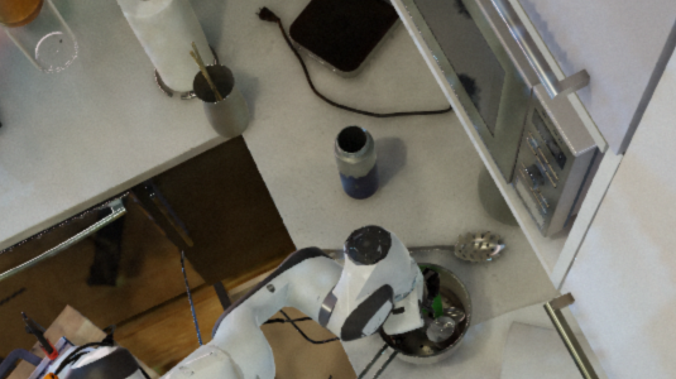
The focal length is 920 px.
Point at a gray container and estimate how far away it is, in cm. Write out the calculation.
Location: (231, 119)
Endpoints: (203, 110), (240, 92)
Size in the image = sqrt((240 - 203)^2 + (110 - 92)^2) = 41 px
Physical size: about 8.0 cm
Distance = focal length * physical size / size in the image = 920 * 8.0 / 41 = 179.5 cm
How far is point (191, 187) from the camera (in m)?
2.084
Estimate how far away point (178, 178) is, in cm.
202.4
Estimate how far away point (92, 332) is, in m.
2.021
